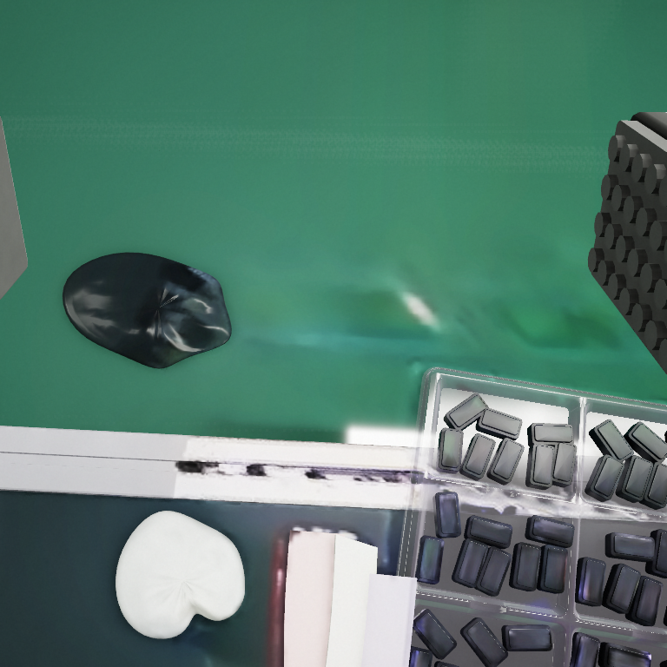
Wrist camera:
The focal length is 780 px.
**farther from camera: the point at [341, 602] or the point at [221, 163]?**
The point at [221, 163] is further away.

**farther from camera: the white cloth at [168, 546] or the point at [478, 209]?**
The point at [478, 209] is further away.

**Camera distance of the point at [86, 613]?**
I'd estimate 0.473 metres.

**Camera distance of the point at [222, 157]?**
I'd estimate 0.590 metres.

**Next, the distance between the point at [405, 378] and the white cloth at [168, 546].**
Roughly 0.188 metres.

